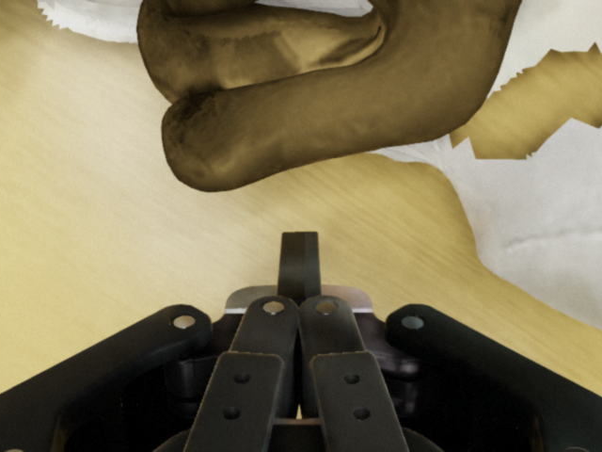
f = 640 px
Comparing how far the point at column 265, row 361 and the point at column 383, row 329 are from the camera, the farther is the point at column 383, row 329.
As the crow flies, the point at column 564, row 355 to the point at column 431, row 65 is 6.5 in.
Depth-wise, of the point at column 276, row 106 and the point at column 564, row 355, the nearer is the point at column 276, row 106.
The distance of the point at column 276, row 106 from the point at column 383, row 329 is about 2.5 in.
